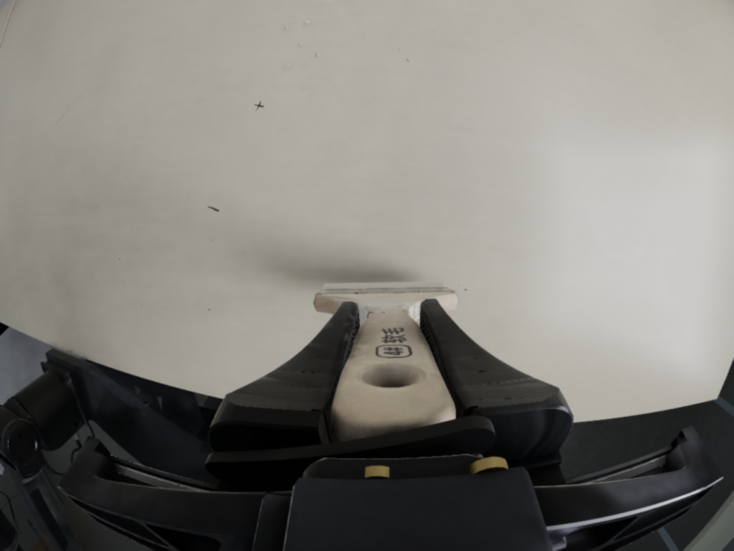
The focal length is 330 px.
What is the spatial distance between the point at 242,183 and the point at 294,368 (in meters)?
0.261

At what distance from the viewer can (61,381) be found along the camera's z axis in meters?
0.309

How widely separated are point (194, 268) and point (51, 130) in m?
0.335

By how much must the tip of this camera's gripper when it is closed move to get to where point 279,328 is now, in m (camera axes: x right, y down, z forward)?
(-0.096, 0.035, 0.196)

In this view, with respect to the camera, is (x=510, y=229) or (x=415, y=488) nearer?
(x=415, y=488)

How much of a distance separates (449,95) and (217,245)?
261 mm

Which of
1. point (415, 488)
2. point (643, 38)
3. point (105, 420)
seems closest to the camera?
point (415, 488)

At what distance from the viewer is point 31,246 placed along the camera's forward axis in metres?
0.328

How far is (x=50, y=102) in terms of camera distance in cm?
27.8

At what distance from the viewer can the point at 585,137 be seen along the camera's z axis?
10.19 inches

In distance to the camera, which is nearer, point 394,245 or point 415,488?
point 415,488

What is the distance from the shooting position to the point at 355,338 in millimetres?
106

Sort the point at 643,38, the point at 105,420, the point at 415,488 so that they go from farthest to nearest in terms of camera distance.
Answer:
1. the point at 105,420
2. the point at 643,38
3. the point at 415,488

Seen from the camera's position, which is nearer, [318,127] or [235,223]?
[318,127]

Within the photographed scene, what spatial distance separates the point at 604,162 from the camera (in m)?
0.262

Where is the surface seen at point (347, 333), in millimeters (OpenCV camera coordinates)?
(-6, 17, 96)

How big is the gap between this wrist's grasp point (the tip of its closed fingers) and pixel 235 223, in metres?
0.231

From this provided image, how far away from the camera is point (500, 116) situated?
0.863 ft

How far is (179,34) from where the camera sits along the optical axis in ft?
0.846

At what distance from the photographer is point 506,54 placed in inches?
9.76

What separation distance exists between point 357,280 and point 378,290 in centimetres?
8.2

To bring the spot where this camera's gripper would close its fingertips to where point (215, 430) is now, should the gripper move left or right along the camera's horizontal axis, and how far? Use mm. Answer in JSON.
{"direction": "left", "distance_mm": 37}

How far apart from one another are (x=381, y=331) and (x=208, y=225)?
258 millimetres

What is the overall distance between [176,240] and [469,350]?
0.324 meters

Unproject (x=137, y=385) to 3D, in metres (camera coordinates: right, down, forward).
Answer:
(-0.321, 0.154, 0.374)

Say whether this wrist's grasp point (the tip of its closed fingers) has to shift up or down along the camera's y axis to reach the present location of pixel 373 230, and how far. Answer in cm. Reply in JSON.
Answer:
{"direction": "up", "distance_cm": 5.7}

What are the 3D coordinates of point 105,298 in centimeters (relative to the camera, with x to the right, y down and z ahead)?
(-33.2, 3.0, 33.2)
